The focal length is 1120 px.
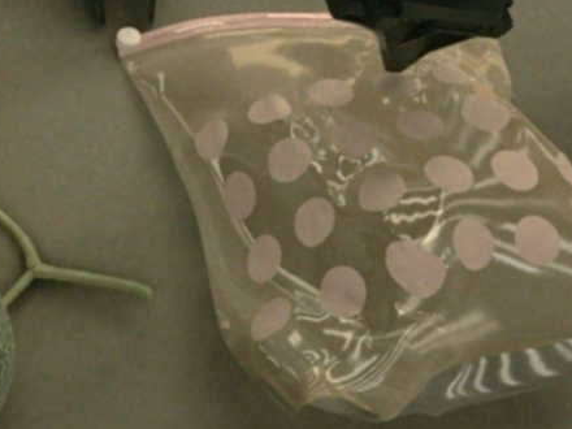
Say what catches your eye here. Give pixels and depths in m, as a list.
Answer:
- translucent zip top bag (421, 293): 0.575 m

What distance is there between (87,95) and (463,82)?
0.246 metres

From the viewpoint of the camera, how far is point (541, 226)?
0.598 m

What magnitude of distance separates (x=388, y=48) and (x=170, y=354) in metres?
0.217

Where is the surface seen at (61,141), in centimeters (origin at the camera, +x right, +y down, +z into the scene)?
(-14.3, -4.7, 71.1)

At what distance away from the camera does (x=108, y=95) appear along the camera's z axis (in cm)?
73.0

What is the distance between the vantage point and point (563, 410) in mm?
673

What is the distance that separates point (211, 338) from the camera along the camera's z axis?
665mm

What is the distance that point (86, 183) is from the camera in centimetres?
70.0

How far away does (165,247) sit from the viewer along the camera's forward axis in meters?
0.687

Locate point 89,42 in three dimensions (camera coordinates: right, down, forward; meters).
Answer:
(-0.133, -0.116, 0.746)

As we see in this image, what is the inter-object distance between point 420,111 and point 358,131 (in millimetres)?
41

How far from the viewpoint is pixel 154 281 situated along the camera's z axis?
677 millimetres

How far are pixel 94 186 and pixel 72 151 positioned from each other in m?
0.029

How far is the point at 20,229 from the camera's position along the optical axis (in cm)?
67.5
